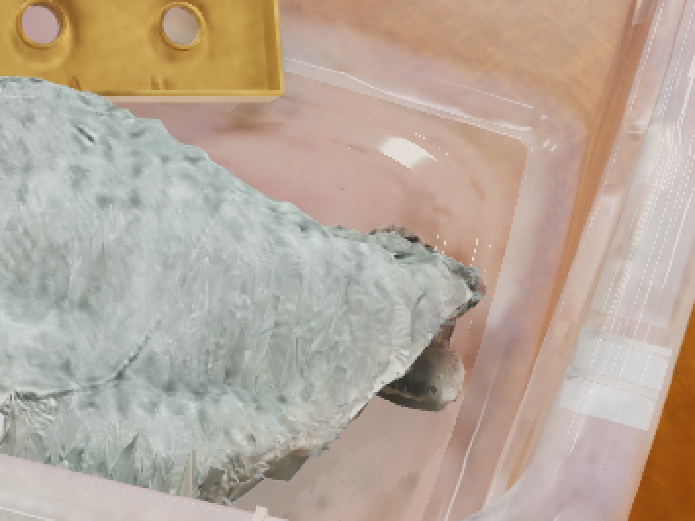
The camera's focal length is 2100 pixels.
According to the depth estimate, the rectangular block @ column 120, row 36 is 53.6 cm from the camera.
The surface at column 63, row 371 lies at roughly 44.8 cm from the camera.
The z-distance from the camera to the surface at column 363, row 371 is 46.1 cm.
